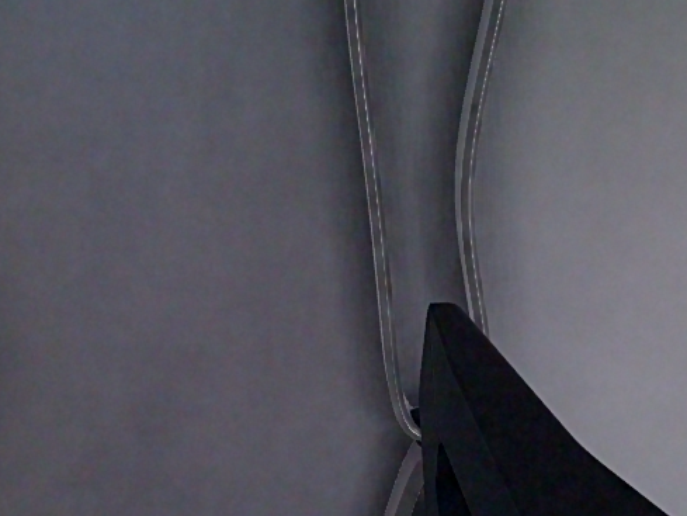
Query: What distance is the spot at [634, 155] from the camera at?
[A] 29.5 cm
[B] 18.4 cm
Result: [B]
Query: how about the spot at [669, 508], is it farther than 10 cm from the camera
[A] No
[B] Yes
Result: [B]
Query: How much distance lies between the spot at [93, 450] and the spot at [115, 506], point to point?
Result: 1.1 cm.
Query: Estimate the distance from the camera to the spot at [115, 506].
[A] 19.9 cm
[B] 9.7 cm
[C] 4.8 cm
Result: [A]
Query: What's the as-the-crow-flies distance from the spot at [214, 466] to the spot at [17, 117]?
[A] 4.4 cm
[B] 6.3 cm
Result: [B]
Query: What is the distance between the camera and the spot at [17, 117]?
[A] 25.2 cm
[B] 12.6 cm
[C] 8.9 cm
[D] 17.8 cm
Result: [D]
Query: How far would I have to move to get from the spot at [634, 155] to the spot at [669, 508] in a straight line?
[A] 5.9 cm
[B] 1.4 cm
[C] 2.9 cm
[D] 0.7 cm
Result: [A]
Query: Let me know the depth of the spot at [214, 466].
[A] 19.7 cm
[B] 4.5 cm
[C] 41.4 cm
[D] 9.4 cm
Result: [A]
